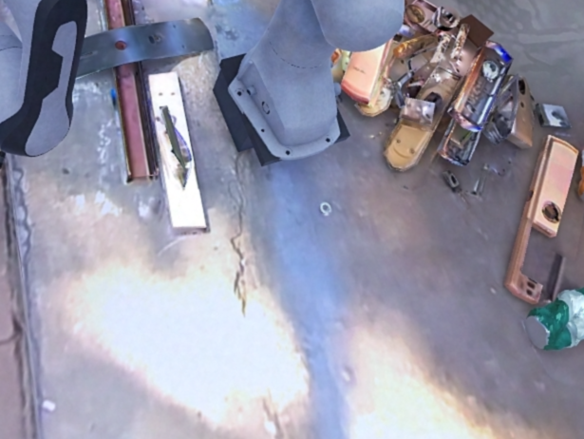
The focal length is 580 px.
Tell me if the curved metal strap seen at (169,31) is beyond 0.65 m from the camera. Yes or no? Answer: yes
The copper-coloured metal plate seen at (551,177) to the reddish metal rail seen at (116,2), how far (m)? Answer: roughly 0.989 m
What's the depth to the white plate seen at (168,140) (m)? Answer: roughly 1.065 m
Camera distance of the copper-coloured metal plate seen at (551,177) (m)? Answer: roughly 1.302 m
How far from the camera would you say the spot at pixel (529,227) is (m)? Answer: roughly 1.251 m
Now determine: the reddish metal rail seen at (116,2) or the spot at pixel (284,92), which is farther from the camera? Answer: the reddish metal rail seen at (116,2)
Could you estimate how far the spot at pixel (500,77) is from the camera (m)? Answer: roughly 1.266 m
Check whether the spot at pixel (139,26) lies at a greater depth than the spot at pixel (423,24). Yes or no? Answer: no
